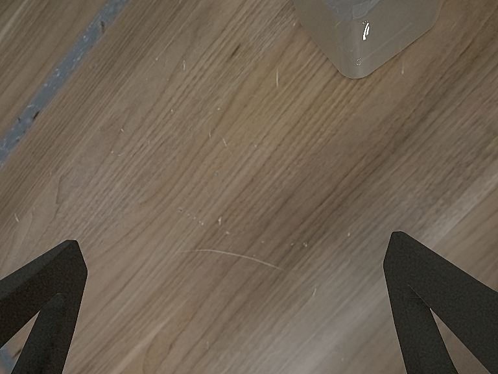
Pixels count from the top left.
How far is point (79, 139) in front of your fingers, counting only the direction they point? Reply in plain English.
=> Moving straight along its axis, the tool tip reaches the level of point (79, 139) after 0.249 meters.
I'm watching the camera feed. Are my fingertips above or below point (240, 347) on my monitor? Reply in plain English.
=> In the shot, the fingertips are above point (240, 347).
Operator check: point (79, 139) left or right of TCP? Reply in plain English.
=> To bring the tool in line with point (79, 139), nudge it left.
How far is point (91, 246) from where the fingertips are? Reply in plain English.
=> From the fingertips, the distance to point (91, 246) comes to 0.283 meters.
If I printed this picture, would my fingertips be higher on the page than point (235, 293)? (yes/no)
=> Yes.
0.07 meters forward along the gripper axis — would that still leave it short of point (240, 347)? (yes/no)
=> Yes.
